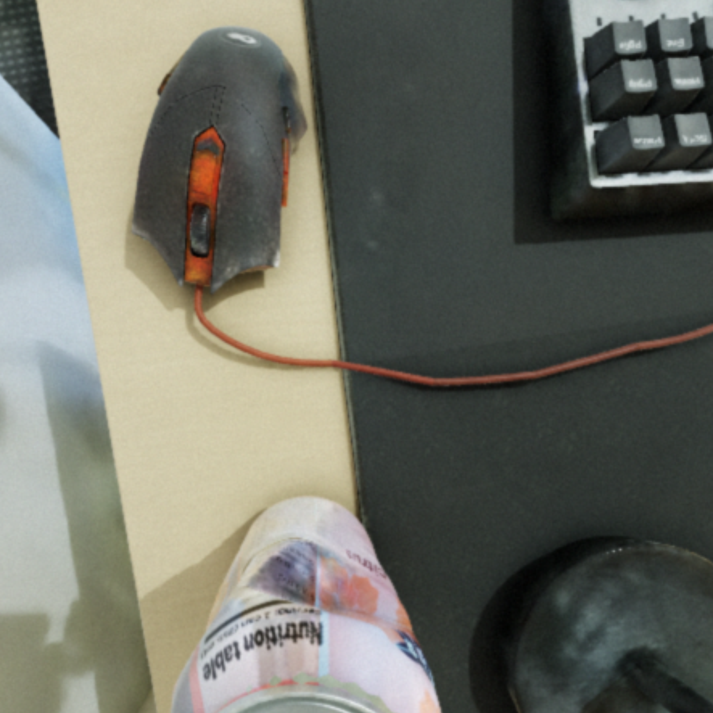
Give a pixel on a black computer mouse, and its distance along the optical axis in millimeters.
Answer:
[251,123], 161 millimeters

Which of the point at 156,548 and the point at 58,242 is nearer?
the point at 156,548

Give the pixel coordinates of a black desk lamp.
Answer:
(599, 620)

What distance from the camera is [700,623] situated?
175mm

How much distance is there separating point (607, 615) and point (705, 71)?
0.776ft

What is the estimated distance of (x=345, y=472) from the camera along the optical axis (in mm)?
182

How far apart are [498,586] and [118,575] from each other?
2.539 feet

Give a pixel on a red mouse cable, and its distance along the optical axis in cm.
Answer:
(651, 343), 20.2 cm

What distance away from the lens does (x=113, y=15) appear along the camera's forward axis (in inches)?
7.67

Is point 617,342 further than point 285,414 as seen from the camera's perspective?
Yes

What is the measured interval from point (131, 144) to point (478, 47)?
18.4cm

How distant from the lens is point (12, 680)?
0.340 metres

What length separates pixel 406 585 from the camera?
17.5 centimetres

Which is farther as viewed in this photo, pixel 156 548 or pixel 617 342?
pixel 617 342

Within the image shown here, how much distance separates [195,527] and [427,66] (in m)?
0.264

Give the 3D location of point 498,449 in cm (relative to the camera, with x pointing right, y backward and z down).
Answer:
(7.0, -19.3, 5.2)

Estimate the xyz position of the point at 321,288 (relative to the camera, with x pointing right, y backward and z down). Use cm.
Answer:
(-2.2, -19.3, -3.1)

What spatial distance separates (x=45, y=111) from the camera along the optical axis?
929 mm

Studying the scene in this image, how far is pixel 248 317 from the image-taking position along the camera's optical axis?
185mm

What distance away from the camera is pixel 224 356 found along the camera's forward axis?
0.180 metres
